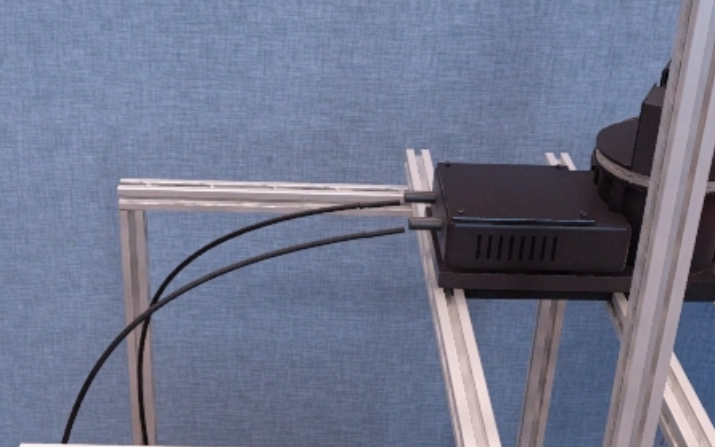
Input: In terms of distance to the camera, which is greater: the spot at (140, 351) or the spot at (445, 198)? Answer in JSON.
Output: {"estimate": "spot at (140, 351)"}
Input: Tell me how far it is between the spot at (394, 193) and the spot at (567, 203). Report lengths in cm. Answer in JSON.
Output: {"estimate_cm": 20.2}
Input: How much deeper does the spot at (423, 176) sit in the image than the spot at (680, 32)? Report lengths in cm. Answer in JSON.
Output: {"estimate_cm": 39.9}
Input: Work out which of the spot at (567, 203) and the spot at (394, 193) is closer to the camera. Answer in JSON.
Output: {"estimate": "spot at (567, 203)"}
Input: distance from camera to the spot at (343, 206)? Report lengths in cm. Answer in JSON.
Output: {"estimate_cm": 73.7}
